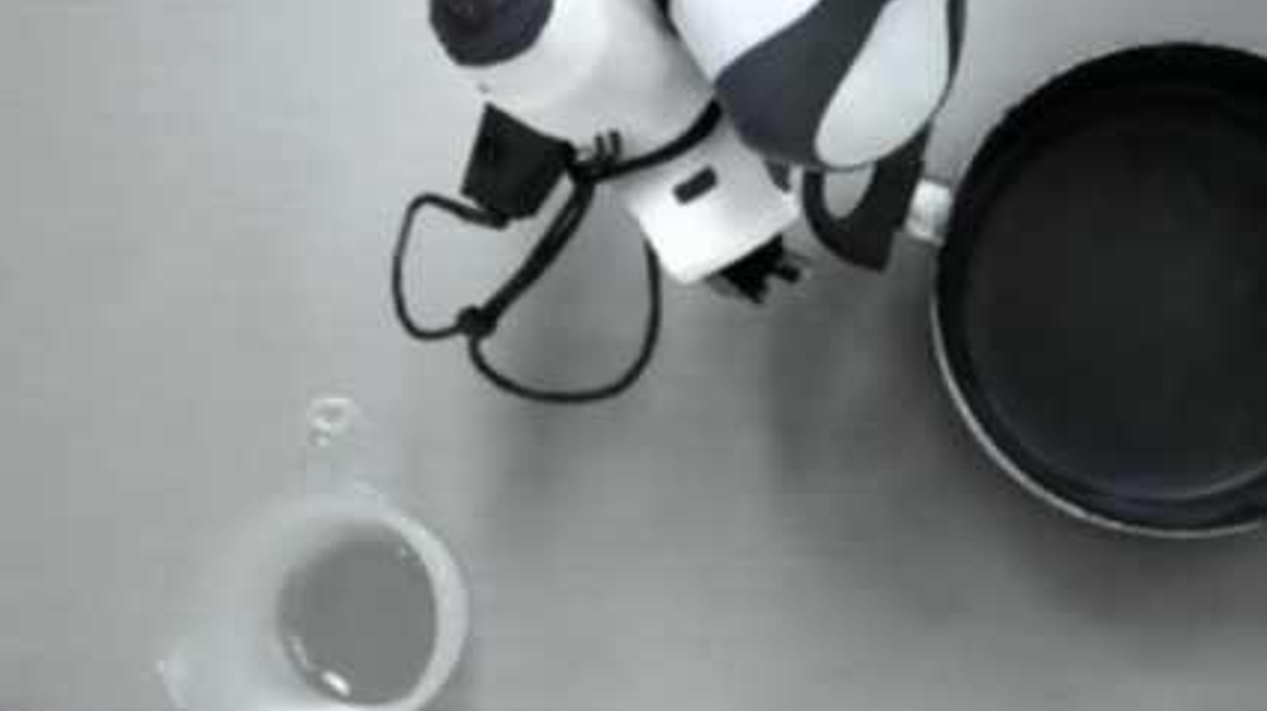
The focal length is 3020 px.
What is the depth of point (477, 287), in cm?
160.6
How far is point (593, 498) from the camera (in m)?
1.593
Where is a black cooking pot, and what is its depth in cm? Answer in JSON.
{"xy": [1173, 293], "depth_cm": 157.5}
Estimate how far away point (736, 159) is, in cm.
131.7
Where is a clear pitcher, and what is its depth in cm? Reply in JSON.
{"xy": [331, 623], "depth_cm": 159.1}
